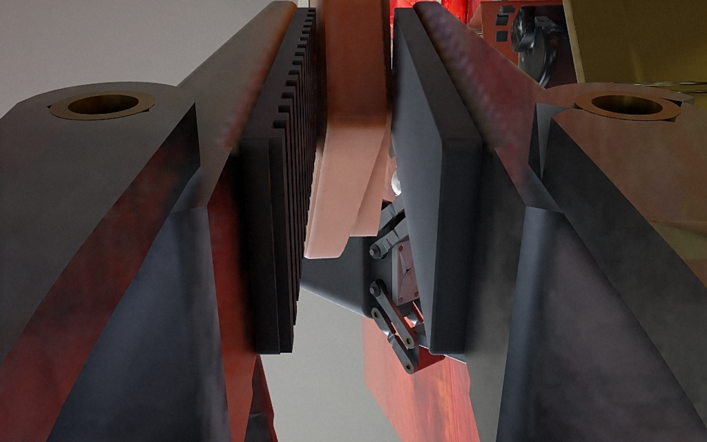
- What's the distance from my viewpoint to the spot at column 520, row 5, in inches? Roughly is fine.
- approx. 16 inches
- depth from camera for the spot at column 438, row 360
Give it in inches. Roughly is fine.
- approx. 19 inches
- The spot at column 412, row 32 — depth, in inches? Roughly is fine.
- approx. 3 inches
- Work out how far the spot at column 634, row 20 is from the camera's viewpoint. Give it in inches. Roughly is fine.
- approx. 8 inches
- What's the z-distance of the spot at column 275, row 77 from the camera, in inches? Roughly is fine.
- approx. 3 inches
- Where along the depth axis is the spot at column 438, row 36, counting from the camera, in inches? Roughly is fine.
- approx. 3 inches
